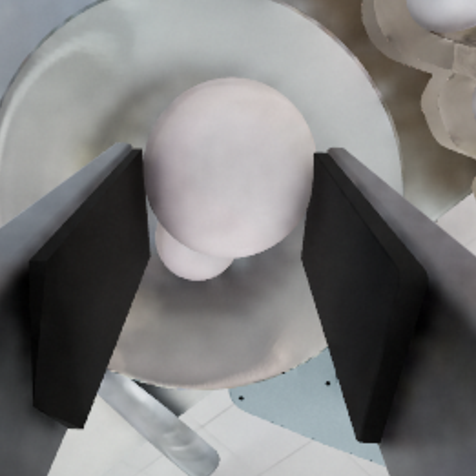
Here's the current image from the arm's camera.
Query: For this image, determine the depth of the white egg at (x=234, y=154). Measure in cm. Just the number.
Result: 7.5
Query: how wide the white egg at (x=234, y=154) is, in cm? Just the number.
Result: 3.7
